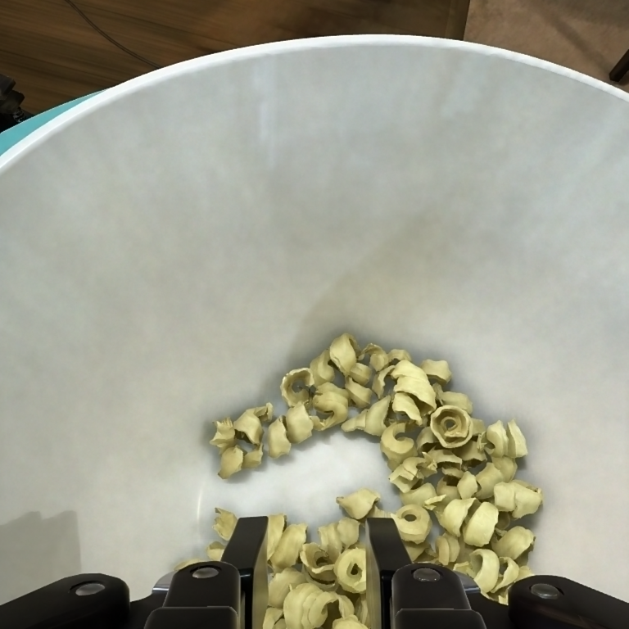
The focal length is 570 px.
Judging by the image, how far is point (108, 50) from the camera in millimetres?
1294

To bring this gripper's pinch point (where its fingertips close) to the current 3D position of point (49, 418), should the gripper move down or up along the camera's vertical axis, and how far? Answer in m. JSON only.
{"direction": "up", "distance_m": 0.025}

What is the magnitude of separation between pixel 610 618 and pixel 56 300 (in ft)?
0.555

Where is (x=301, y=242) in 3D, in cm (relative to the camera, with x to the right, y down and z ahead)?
(-0.5, -3.1, 24.4)

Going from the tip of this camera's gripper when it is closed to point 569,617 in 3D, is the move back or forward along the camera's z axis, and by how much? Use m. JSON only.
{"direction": "back", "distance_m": 0.058}

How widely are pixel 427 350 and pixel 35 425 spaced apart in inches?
7.24

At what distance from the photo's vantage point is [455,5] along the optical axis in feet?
4.735

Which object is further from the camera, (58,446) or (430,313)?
(430,313)

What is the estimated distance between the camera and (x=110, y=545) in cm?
22.3

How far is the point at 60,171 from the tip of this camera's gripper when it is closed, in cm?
12.7

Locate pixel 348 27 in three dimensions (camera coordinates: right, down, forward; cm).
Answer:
(8.2, -69.6, 139.2)

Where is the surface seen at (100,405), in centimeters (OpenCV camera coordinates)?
(-8.1, 3.4, 21.8)

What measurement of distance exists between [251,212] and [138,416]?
97mm

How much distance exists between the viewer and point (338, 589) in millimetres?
261

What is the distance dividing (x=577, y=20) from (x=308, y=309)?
5.144 feet

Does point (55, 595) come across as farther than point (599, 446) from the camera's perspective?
No

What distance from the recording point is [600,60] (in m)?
1.438

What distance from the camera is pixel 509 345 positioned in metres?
0.270

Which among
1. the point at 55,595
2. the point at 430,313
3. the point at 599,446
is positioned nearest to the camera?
the point at 55,595

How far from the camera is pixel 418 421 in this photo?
0.890 feet

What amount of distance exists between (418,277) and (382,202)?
48 mm

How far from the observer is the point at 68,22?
51.52 inches

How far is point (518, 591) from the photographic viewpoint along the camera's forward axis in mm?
94

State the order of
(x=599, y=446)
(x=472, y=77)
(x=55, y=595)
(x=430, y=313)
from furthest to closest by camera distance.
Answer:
1. (x=430, y=313)
2. (x=599, y=446)
3. (x=472, y=77)
4. (x=55, y=595)

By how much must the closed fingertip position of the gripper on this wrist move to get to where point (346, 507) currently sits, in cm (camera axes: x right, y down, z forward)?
(1.5, 2.9, 12.5)

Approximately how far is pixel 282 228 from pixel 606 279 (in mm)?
131
